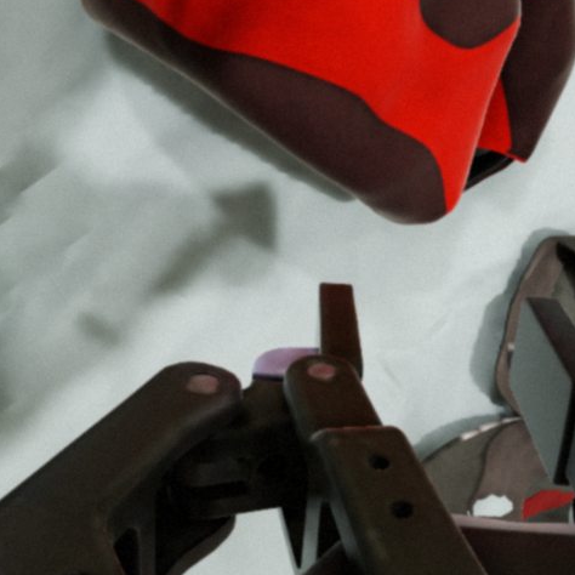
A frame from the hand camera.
Going straight from the surface at (313, 417) to the surface at (533, 406) covers 0.06 metres.
The camera is separated from the surface at (313, 417) by 0.11 metres.
From where the picture was taken, the surface at (362, 302) is about 0.32 metres away.
The nearer to the camera, of the surface at (58, 340) and the surface at (420, 72), is the surface at (420, 72).
In the depth comparison of the surface at (522, 388) and the surface at (161, 467), the closer one is the surface at (161, 467).
The distance between the lens and the surface at (533, 406) is 0.16 metres.
